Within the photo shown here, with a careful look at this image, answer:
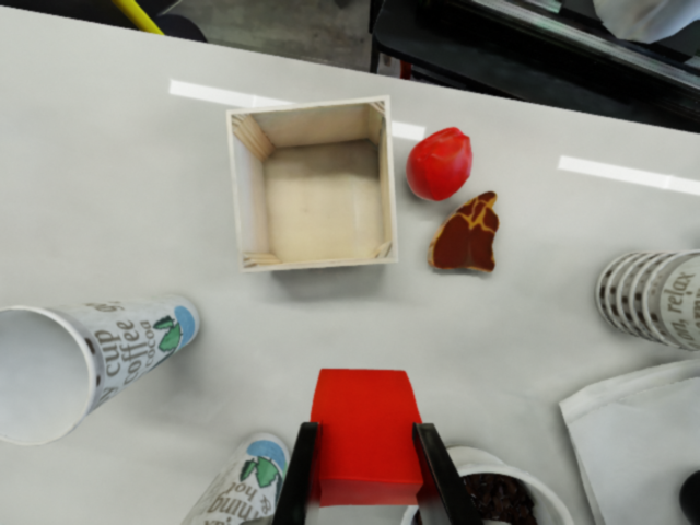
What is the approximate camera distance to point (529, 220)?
0.782 ft

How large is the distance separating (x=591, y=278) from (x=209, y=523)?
0.403 meters

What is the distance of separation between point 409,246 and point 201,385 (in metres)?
0.283

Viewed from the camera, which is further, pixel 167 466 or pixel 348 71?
pixel 167 466

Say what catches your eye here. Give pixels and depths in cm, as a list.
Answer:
- red block [375, 457]: 6.9 cm
- wooden open box [347, 213]: 23.9 cm
- brown toy food [458, 237]: 22.8 cm
- cup [55, 373]: 17.7 cm
- red toy tomato [438, 155]: 18.8 cm

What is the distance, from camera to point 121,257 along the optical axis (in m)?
0.253

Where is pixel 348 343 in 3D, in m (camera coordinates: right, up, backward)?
(-0.002, -0.091, -0.249)

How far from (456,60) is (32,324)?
53.8 centimetres

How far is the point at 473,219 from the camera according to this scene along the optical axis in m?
0.227

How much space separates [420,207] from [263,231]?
0.168m

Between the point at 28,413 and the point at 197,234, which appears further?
the point at 197,234

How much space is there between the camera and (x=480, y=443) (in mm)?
249

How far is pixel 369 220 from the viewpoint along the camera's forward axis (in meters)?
0.239

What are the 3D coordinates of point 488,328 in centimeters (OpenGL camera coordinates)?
(15.1, -7.2, -24.4)

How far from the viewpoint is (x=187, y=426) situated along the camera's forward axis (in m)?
0.258

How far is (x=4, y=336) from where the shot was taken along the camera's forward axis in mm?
154

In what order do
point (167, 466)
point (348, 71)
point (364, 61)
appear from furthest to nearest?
point (364, 61)
point (167, 466)
point (348, 71)

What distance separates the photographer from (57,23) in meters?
0.246
